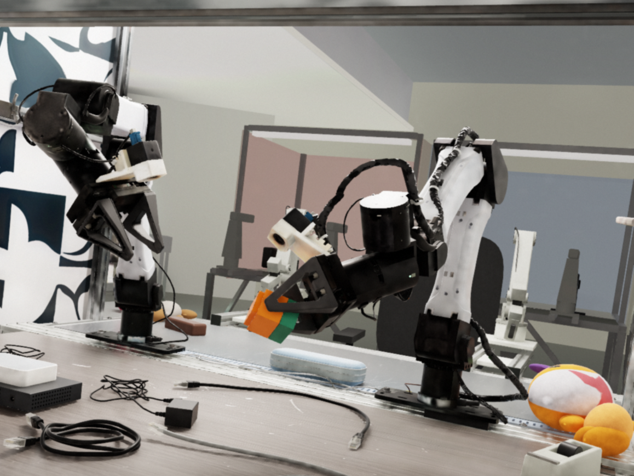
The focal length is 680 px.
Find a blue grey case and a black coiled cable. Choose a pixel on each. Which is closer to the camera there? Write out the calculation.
Blue grey case: pixel (312, 361), depth ≈ 125.9 cm
Black coiled cable: pixel (115, 430), depth ≈ 81.2 cm
Comparison: 81.2 < 125.9
Closer: black coiled cable
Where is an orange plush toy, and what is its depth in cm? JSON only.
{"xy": [592, 404], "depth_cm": 103.9}
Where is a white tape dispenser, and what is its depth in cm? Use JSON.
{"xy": [551, 475], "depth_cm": 80.2}
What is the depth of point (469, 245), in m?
1.073
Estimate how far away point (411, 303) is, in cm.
272.6
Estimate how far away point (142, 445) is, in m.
0.798
